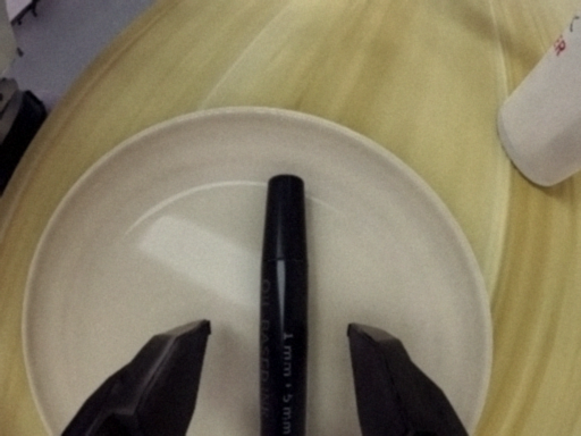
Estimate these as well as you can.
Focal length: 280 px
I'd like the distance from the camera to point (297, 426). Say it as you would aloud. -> seventy-two millimetres
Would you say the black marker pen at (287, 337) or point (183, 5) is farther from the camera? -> point (183, 5)
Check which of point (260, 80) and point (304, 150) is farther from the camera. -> point (260, 80)
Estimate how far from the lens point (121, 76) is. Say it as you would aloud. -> one hundred forty-two millimetres
